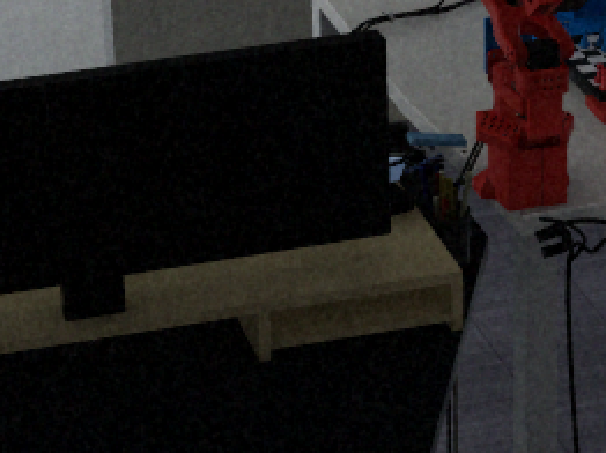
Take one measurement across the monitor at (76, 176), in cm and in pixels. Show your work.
True size ~ 24.9 cm
Edges: (62, 71), (96, 316)
Size in pixels = sqrt((96 - 62)**2 + (316 - 71)**2) = 247 px
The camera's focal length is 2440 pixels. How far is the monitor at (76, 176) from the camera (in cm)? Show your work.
Depth = focal length * true size / size in pixels = 2440 * 24.9 / 247 = 246.0 cm
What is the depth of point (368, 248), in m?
2.49
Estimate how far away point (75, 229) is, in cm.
234.9
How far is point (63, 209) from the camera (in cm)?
233.9
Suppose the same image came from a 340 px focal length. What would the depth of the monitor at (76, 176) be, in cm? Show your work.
Depth = focal length * true size / size in pixels = 340 * 24.9 / 247 = 34.3 cm
